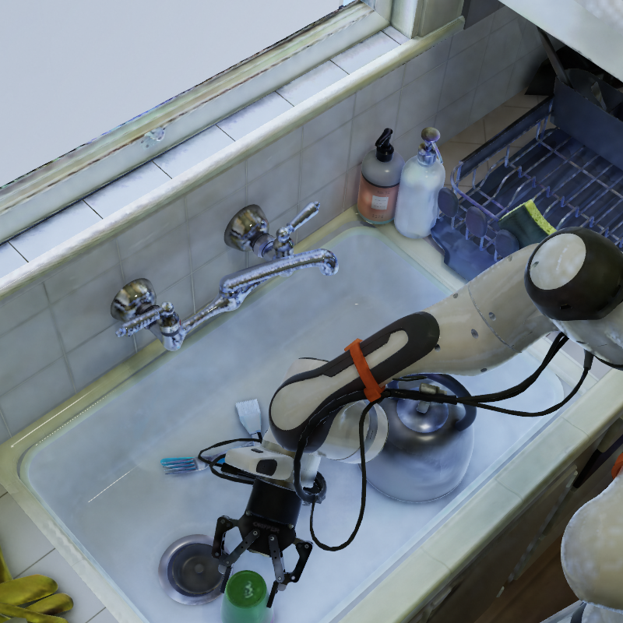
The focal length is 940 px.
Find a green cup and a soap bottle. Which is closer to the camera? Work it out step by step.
Green cup: at (238, 617), depth ≈ 130.7 cm
Soap bottle: at (373, 181), depth ≈ 150.5 cm
Depths: 130.7 < 150.5
Answer: green cup
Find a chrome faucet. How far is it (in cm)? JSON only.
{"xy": [252, 220], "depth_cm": 136.2}
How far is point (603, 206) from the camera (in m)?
1.656
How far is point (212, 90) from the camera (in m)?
1.264
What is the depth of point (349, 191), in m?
1.566
